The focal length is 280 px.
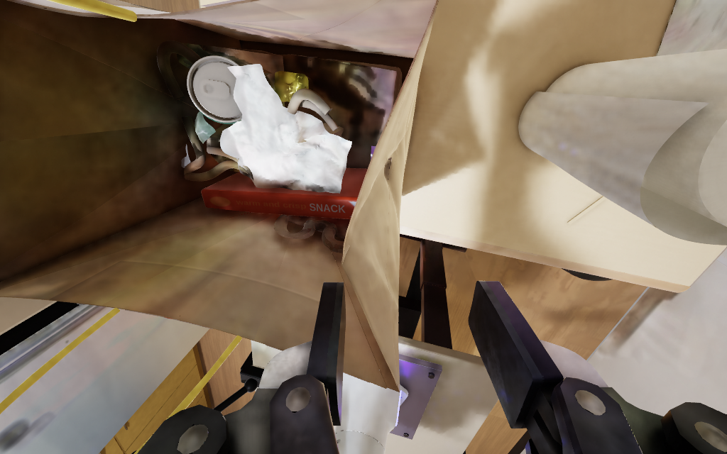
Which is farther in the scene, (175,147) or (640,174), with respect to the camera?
(175,147)

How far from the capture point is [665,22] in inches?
13.31

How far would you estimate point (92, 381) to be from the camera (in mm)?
1154

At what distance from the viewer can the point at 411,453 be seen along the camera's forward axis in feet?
2.75

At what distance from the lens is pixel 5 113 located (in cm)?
16.2

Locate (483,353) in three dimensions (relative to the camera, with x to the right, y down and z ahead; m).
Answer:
(0.040, 0.042, 0.092)

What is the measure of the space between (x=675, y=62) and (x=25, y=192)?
1.572 ft

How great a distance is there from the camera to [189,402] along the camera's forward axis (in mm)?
134

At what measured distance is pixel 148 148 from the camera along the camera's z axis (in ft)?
0.88

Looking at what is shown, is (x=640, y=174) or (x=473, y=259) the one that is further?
(x=473, y=259)

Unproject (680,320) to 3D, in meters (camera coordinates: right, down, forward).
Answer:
(1.277, 0.376, 1.109)

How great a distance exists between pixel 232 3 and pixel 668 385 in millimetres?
1766

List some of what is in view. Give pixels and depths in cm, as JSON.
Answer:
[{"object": "crumpled napkin", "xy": [316, 157], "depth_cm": 26.9}]

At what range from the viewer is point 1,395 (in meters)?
0.87

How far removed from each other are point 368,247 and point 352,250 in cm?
3.5

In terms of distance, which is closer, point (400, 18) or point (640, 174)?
point (400, 18)

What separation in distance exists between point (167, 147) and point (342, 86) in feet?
0.69

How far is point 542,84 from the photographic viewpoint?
1.280 ft
